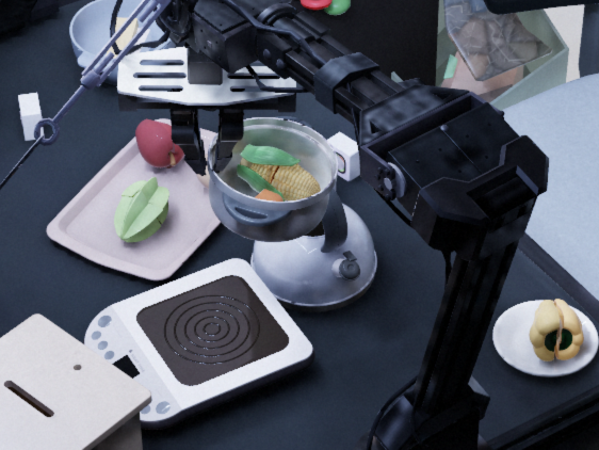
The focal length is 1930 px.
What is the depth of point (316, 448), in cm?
173.9
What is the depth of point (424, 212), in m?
1.300
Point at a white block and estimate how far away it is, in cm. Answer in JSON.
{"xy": [28, 123], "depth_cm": 204.9}
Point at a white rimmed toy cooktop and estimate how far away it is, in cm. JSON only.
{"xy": [162, 342], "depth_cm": 179.3}
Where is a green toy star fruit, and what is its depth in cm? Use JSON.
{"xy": [141, 219], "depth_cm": 192.7}
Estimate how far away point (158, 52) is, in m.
1.639
